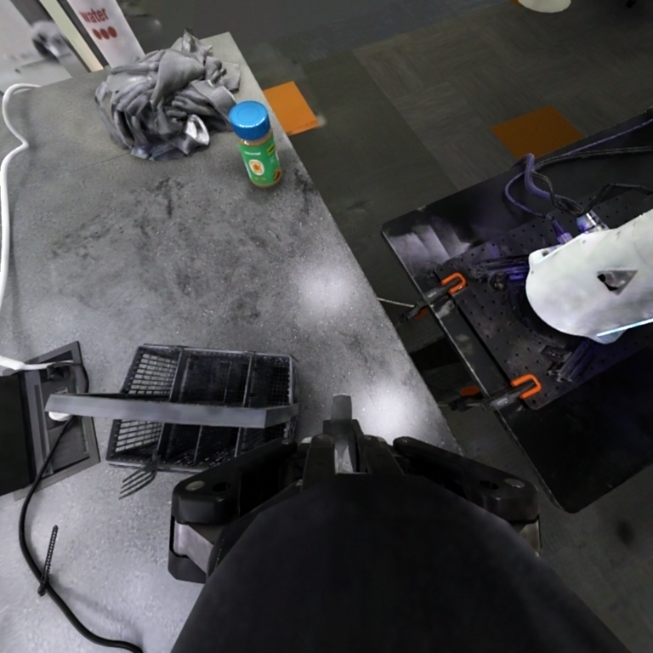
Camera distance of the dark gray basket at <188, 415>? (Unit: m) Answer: 0.210 metres from the camera.
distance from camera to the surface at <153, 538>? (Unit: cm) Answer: Its depth is about 36.6 centimetres.
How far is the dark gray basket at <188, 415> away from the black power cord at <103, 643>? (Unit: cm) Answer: Roughly 40.4 centimetres.
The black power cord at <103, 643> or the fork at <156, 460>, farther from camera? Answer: The black power cord, it's more distant.
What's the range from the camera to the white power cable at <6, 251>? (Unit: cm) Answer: Around 50.1 centimetres.
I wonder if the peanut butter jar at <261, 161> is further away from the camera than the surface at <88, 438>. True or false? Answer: True
